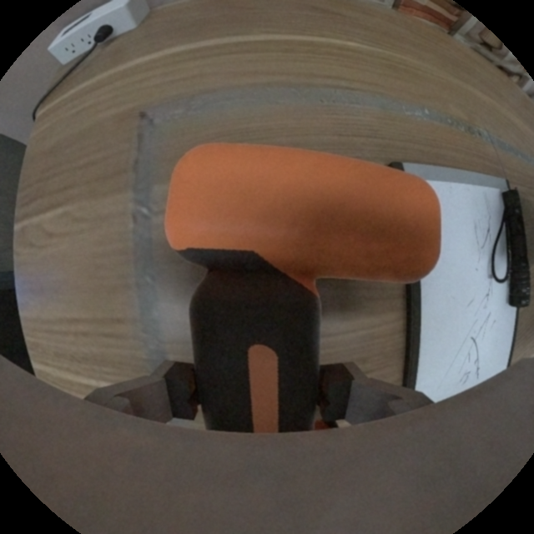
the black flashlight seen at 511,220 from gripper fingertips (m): 0.296
